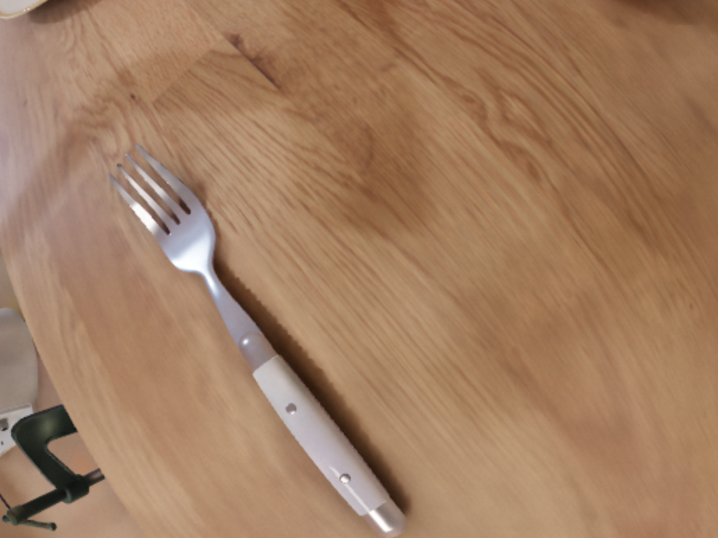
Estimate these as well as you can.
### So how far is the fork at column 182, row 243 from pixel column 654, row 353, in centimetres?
20.5

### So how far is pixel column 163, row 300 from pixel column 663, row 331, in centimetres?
21.6

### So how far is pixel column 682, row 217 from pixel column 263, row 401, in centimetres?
19.6

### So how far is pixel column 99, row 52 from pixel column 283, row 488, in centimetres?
27.3

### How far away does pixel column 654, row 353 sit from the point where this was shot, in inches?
5.2

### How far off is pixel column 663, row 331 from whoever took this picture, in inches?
5.2

